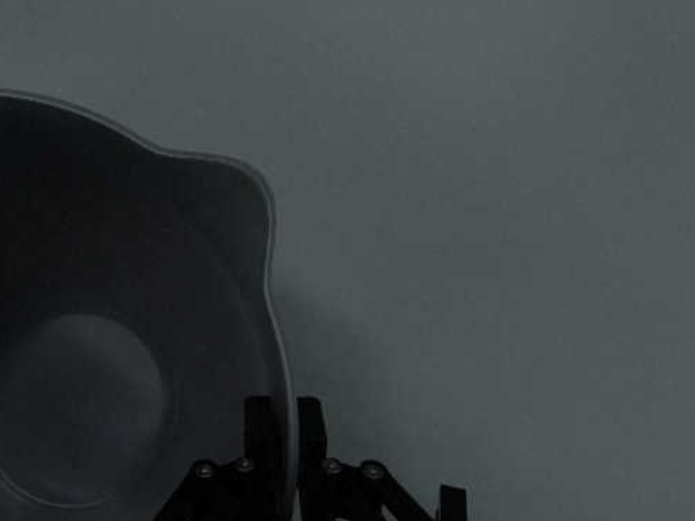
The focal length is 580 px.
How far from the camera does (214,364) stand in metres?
0.251

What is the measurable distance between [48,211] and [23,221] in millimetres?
14

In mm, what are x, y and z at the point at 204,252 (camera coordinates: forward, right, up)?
(212, -55, 3)

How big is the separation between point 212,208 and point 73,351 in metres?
0.149

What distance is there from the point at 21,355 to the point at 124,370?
0.175 ft

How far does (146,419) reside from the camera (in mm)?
272

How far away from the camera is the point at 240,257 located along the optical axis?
17.5 cm

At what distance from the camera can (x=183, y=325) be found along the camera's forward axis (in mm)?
261

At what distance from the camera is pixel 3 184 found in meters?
0.214

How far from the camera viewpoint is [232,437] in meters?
0.236

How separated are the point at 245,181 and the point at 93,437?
175 millimetres

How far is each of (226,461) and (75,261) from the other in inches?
4.62

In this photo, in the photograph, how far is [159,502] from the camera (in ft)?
0.827

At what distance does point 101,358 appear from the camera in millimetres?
273

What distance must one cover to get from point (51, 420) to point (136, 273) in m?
0.086

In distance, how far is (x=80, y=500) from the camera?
0.260m

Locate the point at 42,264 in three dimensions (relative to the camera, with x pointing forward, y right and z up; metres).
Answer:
(0.256, -0.148, -0.002)

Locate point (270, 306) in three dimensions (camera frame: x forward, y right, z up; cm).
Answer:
(16.1, -2.3, -1.3)
